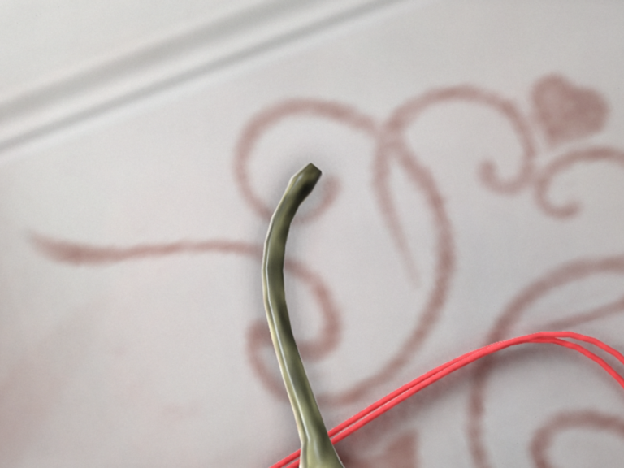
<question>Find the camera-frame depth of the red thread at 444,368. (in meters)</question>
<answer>0.126 m</answer>
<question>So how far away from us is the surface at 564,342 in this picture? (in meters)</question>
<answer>0.125 m</answer>
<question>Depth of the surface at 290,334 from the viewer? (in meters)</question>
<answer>0.105 m</answer>
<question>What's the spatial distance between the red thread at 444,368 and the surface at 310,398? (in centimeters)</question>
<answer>3.1 cm</answer>
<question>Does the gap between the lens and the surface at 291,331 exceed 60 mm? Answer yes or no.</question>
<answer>yes</answer>
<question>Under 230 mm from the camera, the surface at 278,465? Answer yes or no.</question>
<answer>yes</answer>
